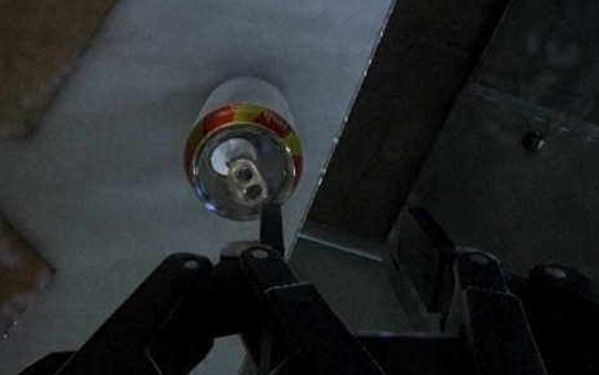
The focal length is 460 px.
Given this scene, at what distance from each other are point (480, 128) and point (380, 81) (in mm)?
264

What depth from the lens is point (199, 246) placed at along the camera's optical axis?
1.264 ft

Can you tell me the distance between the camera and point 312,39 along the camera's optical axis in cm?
33.3

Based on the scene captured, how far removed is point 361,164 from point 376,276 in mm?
274

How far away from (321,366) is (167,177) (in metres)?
0.30

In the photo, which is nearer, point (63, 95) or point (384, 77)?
point (63, 95)

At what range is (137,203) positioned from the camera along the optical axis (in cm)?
36.6

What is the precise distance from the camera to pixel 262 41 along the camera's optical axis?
33.0 centimetres

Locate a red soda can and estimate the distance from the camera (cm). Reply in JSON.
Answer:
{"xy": [256, 155], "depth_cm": 23.5}

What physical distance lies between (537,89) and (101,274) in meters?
0.71

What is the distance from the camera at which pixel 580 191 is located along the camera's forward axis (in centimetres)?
63.1

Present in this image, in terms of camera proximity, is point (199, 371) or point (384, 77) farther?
point (384, 77)

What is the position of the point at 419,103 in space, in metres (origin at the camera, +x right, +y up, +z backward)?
(0.279, 0.196, -1.099)

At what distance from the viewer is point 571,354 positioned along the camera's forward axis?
0.13m

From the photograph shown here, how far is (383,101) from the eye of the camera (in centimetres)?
108.9

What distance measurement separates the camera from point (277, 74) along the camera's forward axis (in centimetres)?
33.9

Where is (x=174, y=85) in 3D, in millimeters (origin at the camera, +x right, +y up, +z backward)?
(-93, 75, -335)

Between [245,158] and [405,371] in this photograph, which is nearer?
[405,371]
